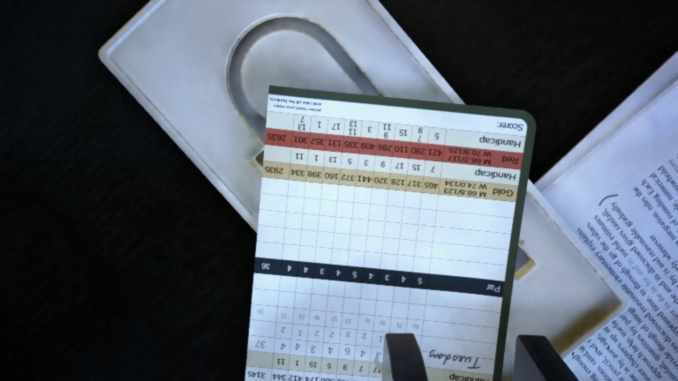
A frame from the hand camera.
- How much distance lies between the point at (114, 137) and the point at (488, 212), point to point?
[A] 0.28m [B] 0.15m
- B
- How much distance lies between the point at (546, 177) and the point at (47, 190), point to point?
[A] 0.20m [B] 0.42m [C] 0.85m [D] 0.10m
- A
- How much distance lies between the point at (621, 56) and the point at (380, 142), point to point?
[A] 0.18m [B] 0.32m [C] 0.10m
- C
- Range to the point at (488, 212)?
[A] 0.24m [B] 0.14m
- A
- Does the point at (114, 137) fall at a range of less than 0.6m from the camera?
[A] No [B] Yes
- B
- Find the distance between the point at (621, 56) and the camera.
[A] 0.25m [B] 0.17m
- A
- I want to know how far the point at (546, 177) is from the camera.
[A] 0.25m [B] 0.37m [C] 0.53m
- A
